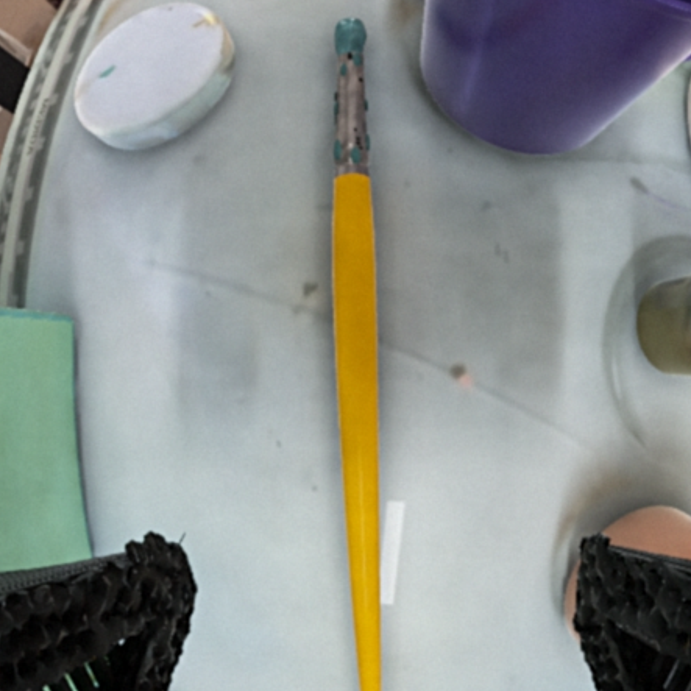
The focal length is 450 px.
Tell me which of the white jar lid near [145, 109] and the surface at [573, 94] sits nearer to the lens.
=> The surface at [573, 94].
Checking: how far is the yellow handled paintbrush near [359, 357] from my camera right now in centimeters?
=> 13.7 centimetres.
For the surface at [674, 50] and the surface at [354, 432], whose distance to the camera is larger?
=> The surface at [354, 432].
